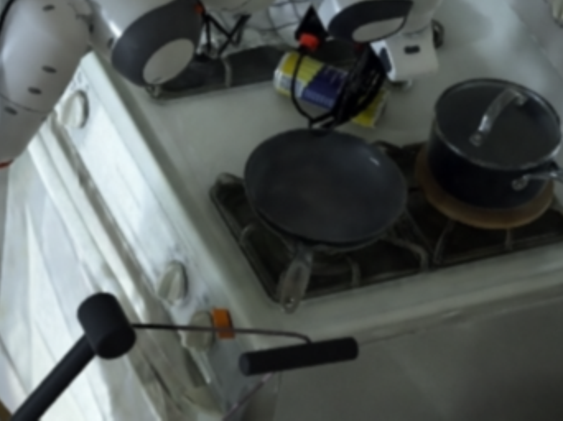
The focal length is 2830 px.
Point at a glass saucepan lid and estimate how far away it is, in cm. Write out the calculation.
Location: (489, 132)
Edges: (432, 124), (560, 124)
Apparent span = 560 − 432 = 128 px
Physical span ≈ 16.9 cm
Distance from the camera = focal length × physical span / apparent span = 2830 × 16.9 / 128 = 373.6 cm
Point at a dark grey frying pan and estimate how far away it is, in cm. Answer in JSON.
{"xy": [313, 188], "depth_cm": 358.9}
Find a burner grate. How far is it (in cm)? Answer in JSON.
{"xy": [218, 208], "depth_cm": 358.9}
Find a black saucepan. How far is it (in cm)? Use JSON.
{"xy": [455, 181], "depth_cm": 356.8}
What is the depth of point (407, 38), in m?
3.550
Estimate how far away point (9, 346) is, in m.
4.280
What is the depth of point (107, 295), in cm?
302.6
